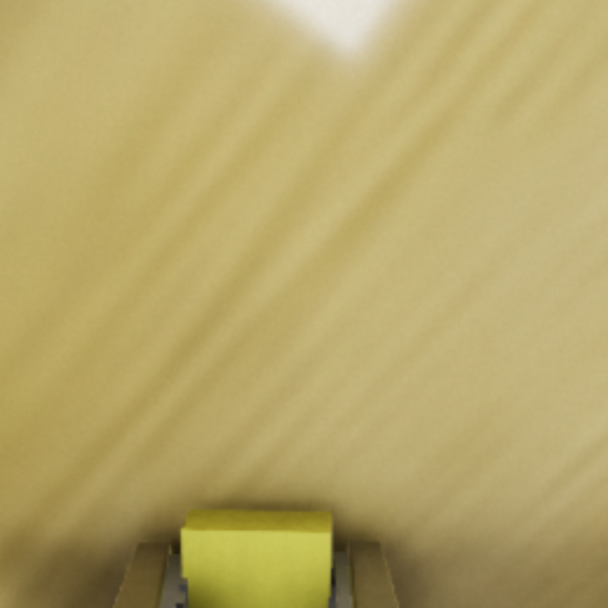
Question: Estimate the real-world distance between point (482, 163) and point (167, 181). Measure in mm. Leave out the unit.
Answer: 38

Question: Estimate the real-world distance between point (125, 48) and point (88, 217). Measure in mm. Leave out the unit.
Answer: 21

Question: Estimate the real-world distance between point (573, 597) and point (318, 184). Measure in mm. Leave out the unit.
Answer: 73

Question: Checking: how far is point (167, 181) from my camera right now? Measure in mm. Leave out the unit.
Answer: 123

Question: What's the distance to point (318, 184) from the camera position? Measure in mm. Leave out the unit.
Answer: 123

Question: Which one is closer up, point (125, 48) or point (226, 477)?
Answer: point (125, 48)

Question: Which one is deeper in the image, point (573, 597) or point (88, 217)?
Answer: point (573, 597)

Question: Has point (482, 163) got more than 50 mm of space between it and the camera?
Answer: yes

